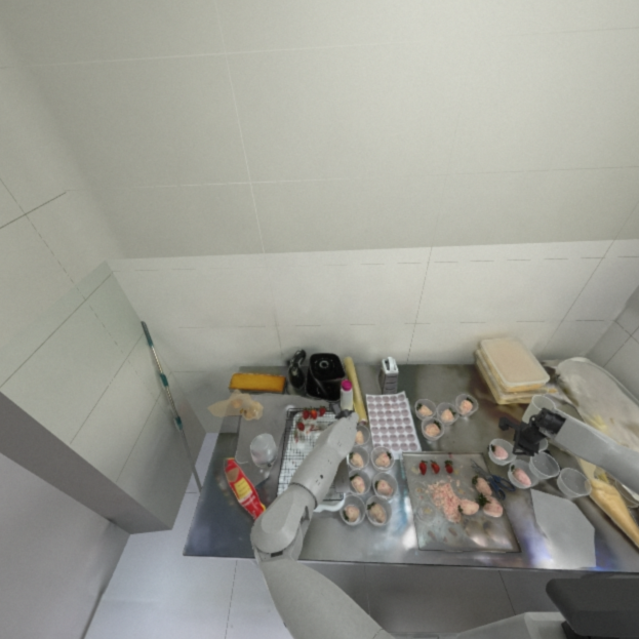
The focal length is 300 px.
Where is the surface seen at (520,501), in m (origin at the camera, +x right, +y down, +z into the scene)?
(0.775, 0.705, 1.150)

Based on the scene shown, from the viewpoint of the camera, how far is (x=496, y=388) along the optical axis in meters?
1.430

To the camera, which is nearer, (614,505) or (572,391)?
(614,505)

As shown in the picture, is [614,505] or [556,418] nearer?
[556,418]

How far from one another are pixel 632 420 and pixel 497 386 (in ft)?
1.654

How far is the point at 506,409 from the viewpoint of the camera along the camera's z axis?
144.5 centimetres

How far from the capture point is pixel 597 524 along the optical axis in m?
1.081

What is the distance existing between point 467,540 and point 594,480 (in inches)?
22.05

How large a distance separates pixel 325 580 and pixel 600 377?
5.185ft

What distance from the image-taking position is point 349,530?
3.630 ft

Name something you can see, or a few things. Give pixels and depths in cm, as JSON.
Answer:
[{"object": "empty clear cup", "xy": [551, 470], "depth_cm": 121.6}, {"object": "yellow loaf cake", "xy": [238, 383], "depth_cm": 159.8}, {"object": "flat sheet", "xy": [564, 513], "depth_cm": 110.5}, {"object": "steel tray", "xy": [481, 527], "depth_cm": 109.0}]

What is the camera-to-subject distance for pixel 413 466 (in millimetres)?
1267

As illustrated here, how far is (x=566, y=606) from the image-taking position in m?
0.368

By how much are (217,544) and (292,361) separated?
812 mm

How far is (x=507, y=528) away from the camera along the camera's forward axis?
3.556 ft

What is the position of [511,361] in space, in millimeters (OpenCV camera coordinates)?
(919, 208, 1428)

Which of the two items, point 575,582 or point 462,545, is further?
point 462,545

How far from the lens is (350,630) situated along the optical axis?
0.512 metres
